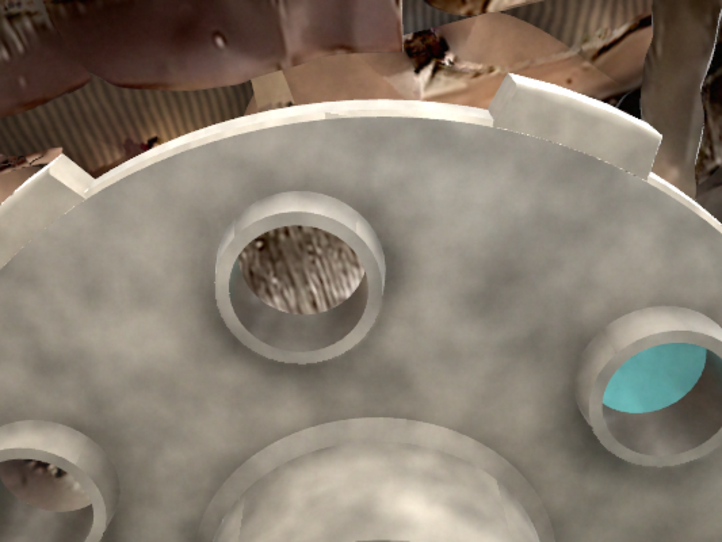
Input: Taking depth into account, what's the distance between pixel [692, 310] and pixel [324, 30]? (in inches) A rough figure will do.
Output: That's roughly 17 in.
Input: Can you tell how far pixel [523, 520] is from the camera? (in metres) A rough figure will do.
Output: Close to 0.11 m.
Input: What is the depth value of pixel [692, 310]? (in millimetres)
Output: It's roughly 104 mm from the lens.
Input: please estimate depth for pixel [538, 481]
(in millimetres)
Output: Pixel [538, 481] sits about 114 mm away.
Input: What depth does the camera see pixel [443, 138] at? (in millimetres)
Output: 96 mm.
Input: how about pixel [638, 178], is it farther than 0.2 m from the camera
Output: No.
